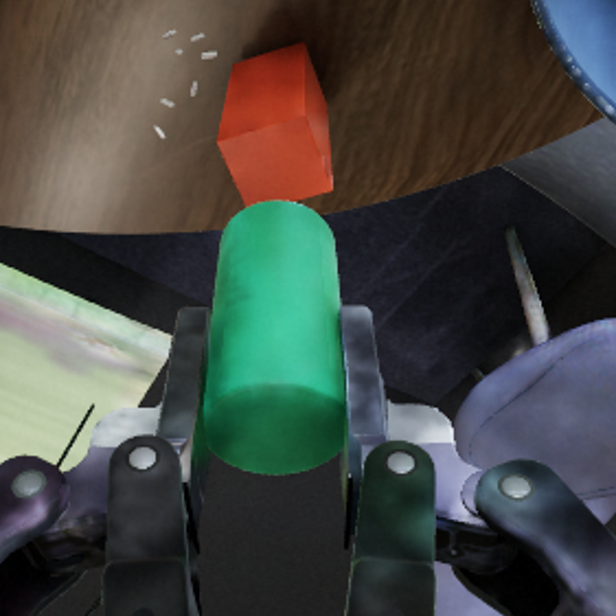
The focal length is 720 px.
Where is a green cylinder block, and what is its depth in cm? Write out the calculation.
Pixel: (266, 297)
Endpoints: (210, 337), (339, 337)
Size in the image = 339 - 210 = 129 px
Actual size ≈ 2.6 cm
Depth = focal length * actual size / size in the image = 720 * 2.6 / 129 = 14.5 cm
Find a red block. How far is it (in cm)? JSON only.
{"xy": [266, 145], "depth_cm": 21.7}
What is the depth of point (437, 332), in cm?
181.9
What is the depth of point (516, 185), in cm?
155.6
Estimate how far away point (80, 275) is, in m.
1.739
